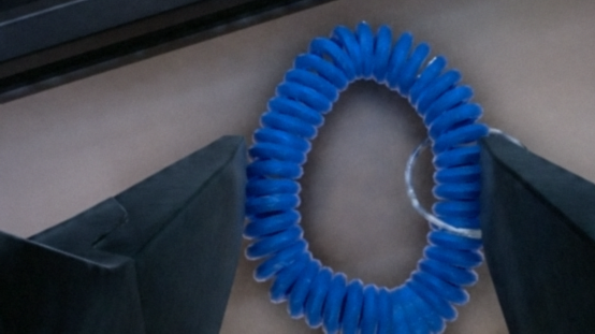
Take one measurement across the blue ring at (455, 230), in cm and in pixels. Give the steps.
Physical span ≈ 5.4 cm
Opposite edges: (318, 326), (428, 44)
Span in the image = √((428 − 318)² + (326 − 44)²) = 303 px
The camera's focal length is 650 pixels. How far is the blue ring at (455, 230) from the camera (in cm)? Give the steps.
Distance from the camera = focal length × physical span / span in the image = 650 × 5.4 / 303 = 11.6 cm
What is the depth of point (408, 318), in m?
0.11
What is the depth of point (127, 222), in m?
0.07
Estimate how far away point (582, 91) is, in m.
0.13
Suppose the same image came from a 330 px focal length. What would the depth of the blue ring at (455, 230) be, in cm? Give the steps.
Distance from the camera = focal length × physical span / span in the image = 330 × 5.4 / 303 = 5.9 cm
